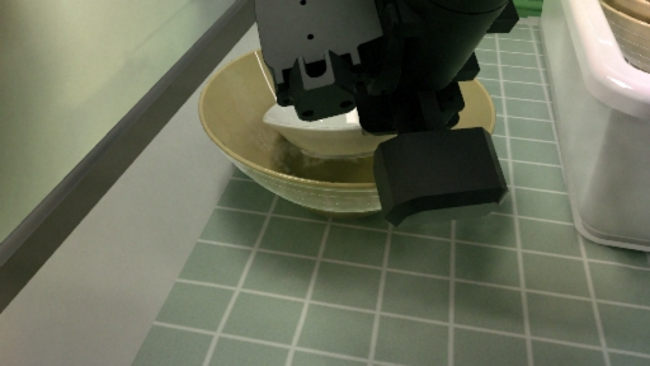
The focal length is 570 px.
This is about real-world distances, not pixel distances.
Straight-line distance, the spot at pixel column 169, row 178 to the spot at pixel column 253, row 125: 8.6 cm.
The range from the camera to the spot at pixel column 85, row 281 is 39.3 cm.
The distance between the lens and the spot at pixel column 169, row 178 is 48.6 cm.
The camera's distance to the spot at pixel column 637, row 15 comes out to 54.5 cm.
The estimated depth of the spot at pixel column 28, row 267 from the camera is 141.4 cm.
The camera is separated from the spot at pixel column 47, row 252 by 145.7 cm.
